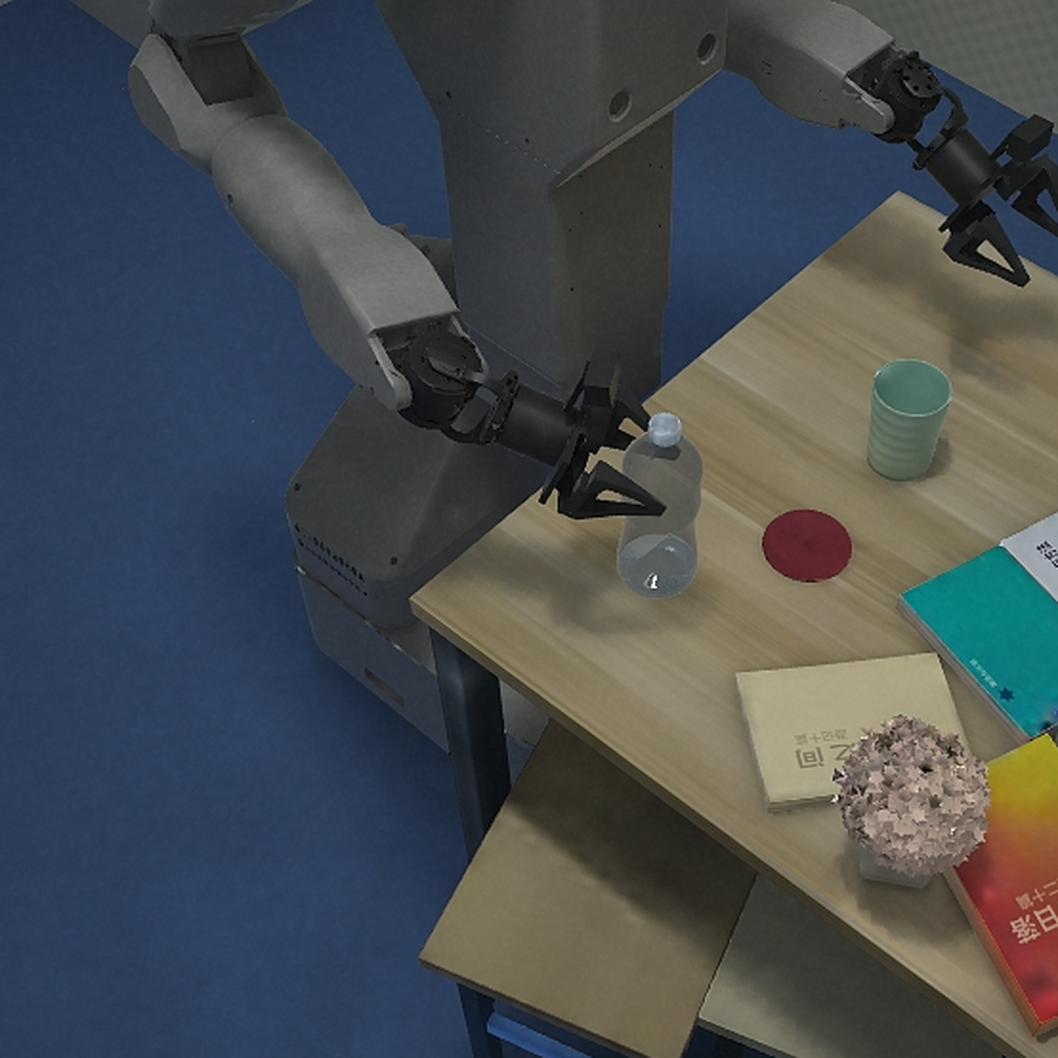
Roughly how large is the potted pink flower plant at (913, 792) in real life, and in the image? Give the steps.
Physical size ≈ 12.7 cm
Endpoints: (886, 720), (943, 870)
Apparent size = √((943 - 886)² + (870 - 720)²) = 160 px
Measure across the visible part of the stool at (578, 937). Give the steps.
Physical size ≈ 28.3 cm
Endpoints: (464, 874), (700, 1006)
Apparent size = √((700 - 464)² + (1006 - 874)²) = 270 px
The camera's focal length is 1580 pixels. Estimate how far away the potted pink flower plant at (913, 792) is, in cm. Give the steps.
Distance from the camera = focal length × physical size / apparent size = 1580 × 12.7 / 160 = 125.4 cm
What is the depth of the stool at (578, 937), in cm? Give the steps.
Distance from the camera = focal length × physical size / apparent size = 1580 × 28.3 / 270 = 165.6 cm
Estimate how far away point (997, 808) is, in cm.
137.1
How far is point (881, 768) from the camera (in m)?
1.24
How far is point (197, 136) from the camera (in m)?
1.44
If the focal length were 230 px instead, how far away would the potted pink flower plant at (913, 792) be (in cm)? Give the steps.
Distance from the camera = focal length × physical size / apparent size = 230 × 12.7 / 160 = 18.3 cm
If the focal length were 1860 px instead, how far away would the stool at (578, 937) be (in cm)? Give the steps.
Distance from the camera = focal length × physical size / apparent size = 1860 × 28.3 / 270 = 195.0 cm
